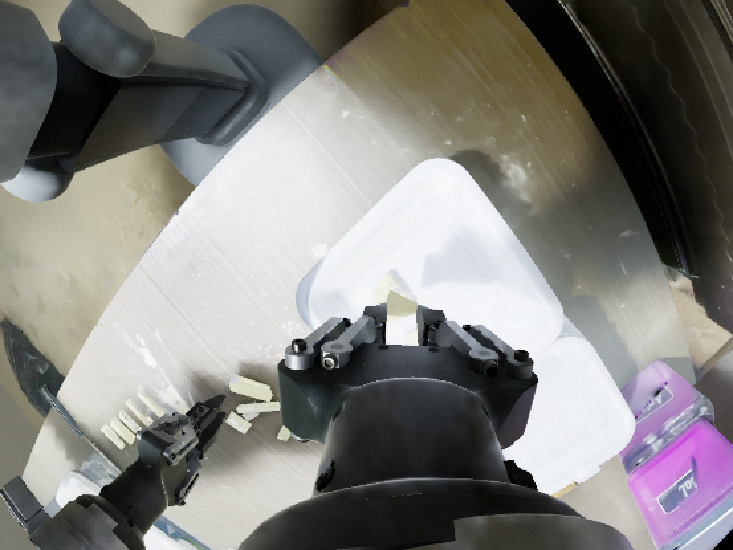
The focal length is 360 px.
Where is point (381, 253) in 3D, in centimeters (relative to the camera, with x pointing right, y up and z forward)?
(1.2, 1.7, 29.1)

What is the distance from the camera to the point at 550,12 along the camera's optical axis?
29.9 cm

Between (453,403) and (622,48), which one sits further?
(622,48)

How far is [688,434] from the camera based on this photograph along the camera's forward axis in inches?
9.42

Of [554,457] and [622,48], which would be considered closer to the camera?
[622,48]

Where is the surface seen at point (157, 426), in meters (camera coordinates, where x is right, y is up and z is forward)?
(-0.184, -0.131, 0.264)

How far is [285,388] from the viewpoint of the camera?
0.384ft

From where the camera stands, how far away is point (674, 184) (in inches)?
11.19

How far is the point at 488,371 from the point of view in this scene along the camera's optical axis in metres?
0.114

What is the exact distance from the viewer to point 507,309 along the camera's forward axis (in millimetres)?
287

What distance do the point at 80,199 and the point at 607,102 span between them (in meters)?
1.915

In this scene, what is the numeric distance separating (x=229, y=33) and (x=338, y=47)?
1.279 ft

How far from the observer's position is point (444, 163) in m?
0.231

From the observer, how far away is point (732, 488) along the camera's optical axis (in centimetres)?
15.7

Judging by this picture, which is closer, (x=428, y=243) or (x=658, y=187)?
(x=428, y=243)

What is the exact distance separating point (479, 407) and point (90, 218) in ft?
6.042

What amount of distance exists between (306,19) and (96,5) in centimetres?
100.2
